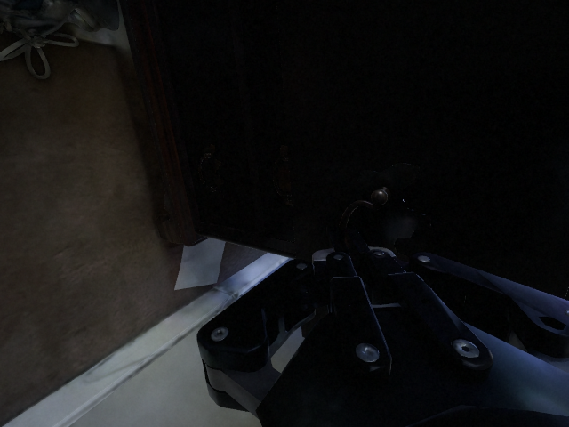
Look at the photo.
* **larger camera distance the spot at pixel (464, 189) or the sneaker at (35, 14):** sneaker at (35, 14)
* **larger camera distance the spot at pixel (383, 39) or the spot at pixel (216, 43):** spot at pixel (216, 43)
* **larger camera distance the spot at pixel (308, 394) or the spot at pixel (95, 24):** spot at pixel (95, 24)
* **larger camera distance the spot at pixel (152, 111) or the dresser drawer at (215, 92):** spot at pixel (152, 111)
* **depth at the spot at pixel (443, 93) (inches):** 4.8
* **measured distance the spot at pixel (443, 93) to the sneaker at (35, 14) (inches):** 20.9
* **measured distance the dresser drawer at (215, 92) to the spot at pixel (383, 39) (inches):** 13.7
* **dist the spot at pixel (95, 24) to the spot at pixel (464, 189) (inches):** 23.3
